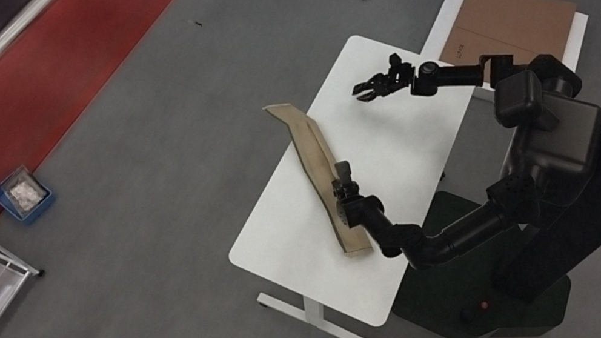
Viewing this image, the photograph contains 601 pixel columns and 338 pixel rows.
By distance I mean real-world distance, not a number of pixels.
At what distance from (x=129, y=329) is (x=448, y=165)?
1880mm

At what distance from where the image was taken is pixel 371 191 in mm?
2009

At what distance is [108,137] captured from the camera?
3.170 meters

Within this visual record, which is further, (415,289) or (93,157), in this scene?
(93,157)

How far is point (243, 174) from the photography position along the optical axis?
2.990 meters

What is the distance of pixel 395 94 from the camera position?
2.236 meters

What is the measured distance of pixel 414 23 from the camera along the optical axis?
11.471 feet

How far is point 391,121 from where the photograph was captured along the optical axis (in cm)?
216.7

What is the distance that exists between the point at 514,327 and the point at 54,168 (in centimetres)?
257.3

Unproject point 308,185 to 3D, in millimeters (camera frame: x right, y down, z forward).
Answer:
(29, 62, 2035)

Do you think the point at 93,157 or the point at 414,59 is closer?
the point at 414,59

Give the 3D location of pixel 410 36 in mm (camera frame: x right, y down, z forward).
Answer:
(721, -867, 3442)

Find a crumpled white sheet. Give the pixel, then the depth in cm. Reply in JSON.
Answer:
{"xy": [22, 189], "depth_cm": 288.5}

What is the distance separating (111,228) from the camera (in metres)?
2.870

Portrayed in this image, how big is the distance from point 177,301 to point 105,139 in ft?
3.690

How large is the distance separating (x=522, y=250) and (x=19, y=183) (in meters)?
2.548

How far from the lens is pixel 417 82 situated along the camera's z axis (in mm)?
1992
